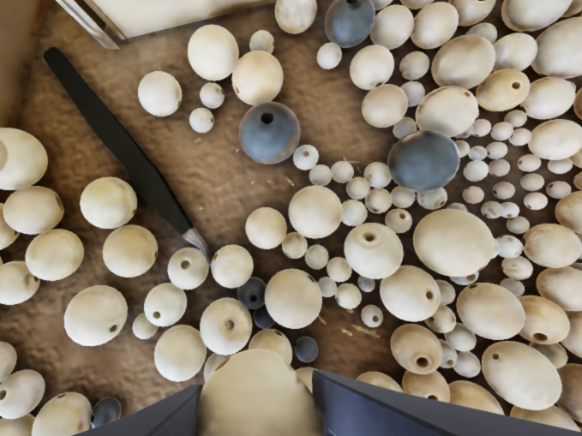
Q1. Distance of the large dark bead seen at column 418, row 161 from the lens?
A: 5.3 inches B: 11.1 inches
A1. A

Q2. How far is the pale bead seen at column 459, row 245 from me, looking through this camera?
A: 5.3 inches B: 10.5 inches C: 7.5 inches
A2. A

Q3. How far from the pale bead seen at column 459, row 245 is the large dark bead seen at column 418, row 161?
A: 1.5 inches B: 0.9 inches
A3. A

Q4. i need the depth for the point at column 430, row 343
A: 5.8 inches B: 8.9 inches
A4. A

Q5. Guess how far the point at column 411, row 383 is from the lens.
A: 2.8 inches B: 6.0 inches
A5. B

Q6. How far back from the lens is the point at column 444, row 286?
A: 13.4 inches B: 6.1 inches
A6. B

Q7. For the log: distance between the point at column 207, row 300 and the point at column 158, row 373?
A: 0.4 inches B: 0.2 inches C: 1.8 inches D: 0.9 inches
A7. C

